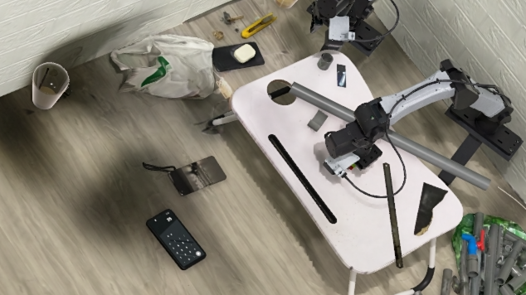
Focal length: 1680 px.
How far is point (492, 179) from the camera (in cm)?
471.3
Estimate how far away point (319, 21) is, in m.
4.240
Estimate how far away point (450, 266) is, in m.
4.511
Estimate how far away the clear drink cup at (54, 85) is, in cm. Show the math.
Real size ≈ 9.4 cm
Opposite edges: (32, 85), (68, 85)
Size in the image = 68 − 32 = 36 px
Depth = focal length × real size ÷ size in the image = 1680 × 9.4 ÷ 36 = 438.7 cm
